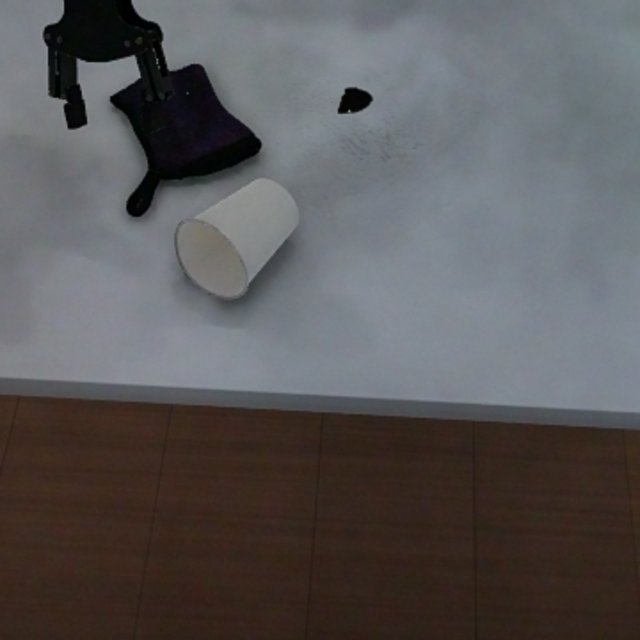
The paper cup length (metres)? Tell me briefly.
I'd say 0.103 meters.
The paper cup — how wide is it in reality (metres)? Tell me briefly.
It's about 0.061 meters across.
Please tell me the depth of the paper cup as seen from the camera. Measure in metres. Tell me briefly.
Looks like 0.888 meters.
